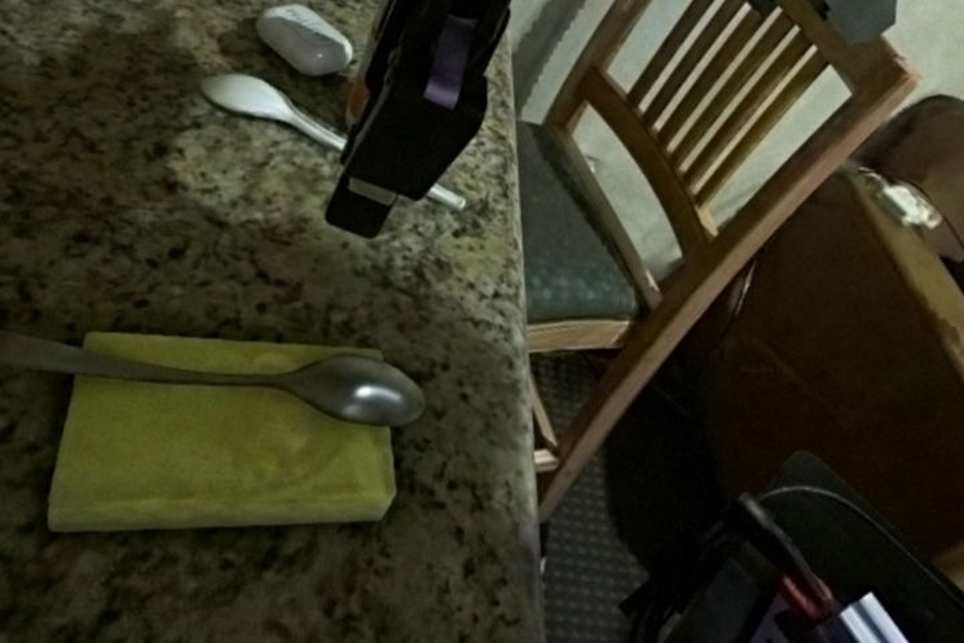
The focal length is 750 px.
[request] Compute the real length of the white pill box at (304, 43). Measure in mm. Return JSON.
[reply] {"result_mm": 59}
